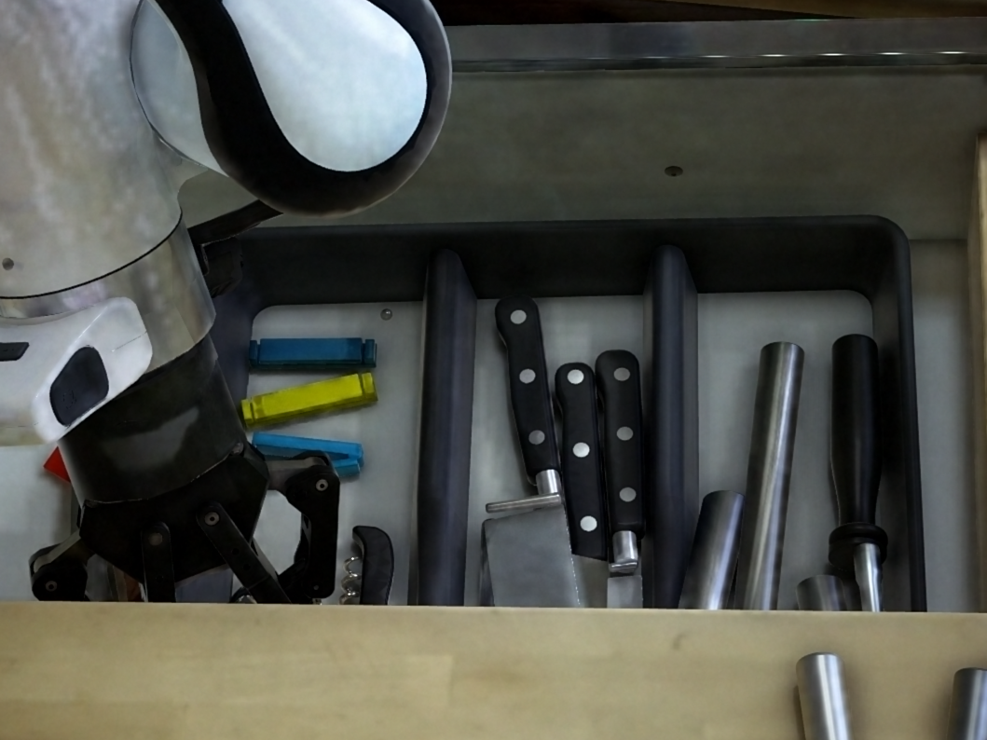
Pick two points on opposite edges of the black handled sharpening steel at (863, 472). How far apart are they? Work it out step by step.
True size ≈ 2.2 cm
Edges: (832, 472), (881, 473)
Size in the image = √((881 - 832)² + (473 - 472)²) = 49 px
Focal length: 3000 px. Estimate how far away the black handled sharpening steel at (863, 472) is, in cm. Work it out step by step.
Distance from the camera = focal length · true size / size in the image = 3000 · 2.2 / 49 = 134.7 cm
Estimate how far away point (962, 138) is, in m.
1.381
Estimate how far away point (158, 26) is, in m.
1.162
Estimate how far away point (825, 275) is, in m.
1.441
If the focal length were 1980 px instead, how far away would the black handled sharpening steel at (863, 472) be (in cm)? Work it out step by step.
Distance from the camera = focal length · true size / size in the image = 1980 · 2.2 / 49 = 88.9 cm
